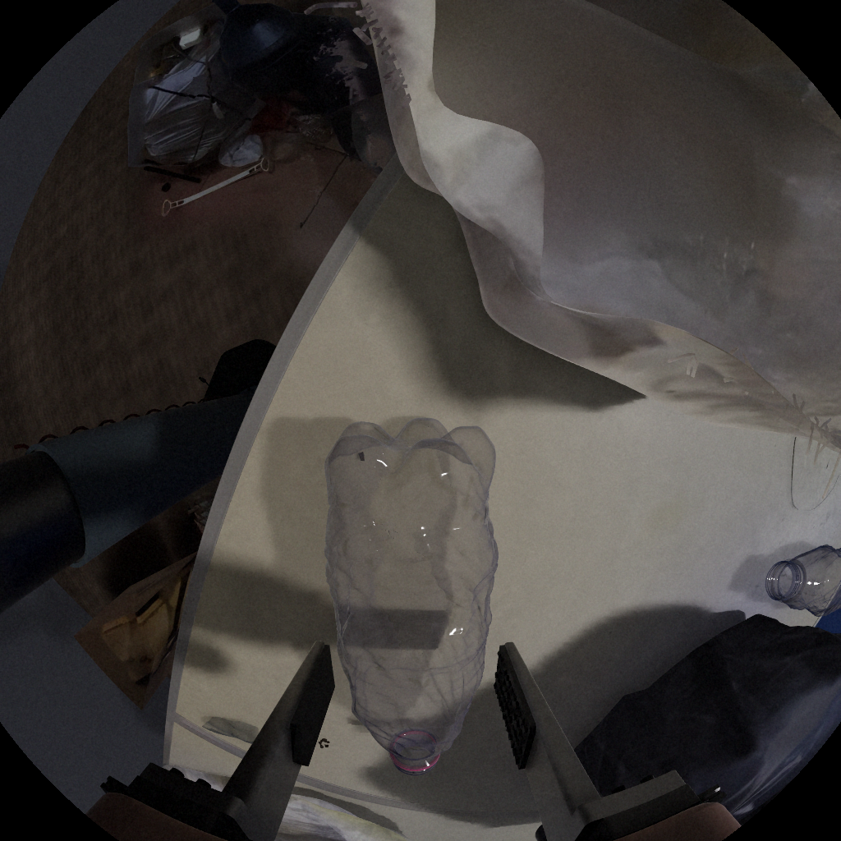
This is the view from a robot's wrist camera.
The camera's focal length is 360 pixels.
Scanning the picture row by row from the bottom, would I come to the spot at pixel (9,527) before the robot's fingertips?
No.

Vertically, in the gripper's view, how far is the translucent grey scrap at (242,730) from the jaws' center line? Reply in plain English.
Moving 126 mm down aligns it.

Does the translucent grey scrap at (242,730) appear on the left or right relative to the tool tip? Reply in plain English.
Going by the photo, left.

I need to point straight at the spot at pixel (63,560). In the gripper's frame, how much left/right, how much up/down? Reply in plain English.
Aligning the claw with the spot at pixel (63,560) in the end effector's frame takes 426 mm to the left and 62 mm down.

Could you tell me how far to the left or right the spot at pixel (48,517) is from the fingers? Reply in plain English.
From here, 414 mm to the left.

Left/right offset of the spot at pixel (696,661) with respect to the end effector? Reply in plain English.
179 mm to the right to line up with the spot at pixel (696,661).

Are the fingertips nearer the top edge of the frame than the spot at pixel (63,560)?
No.

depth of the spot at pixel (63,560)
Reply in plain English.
The spot at pixel (63,560) sits about 250 mm away.

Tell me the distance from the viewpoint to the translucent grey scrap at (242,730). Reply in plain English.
Estimated at 170 mm.

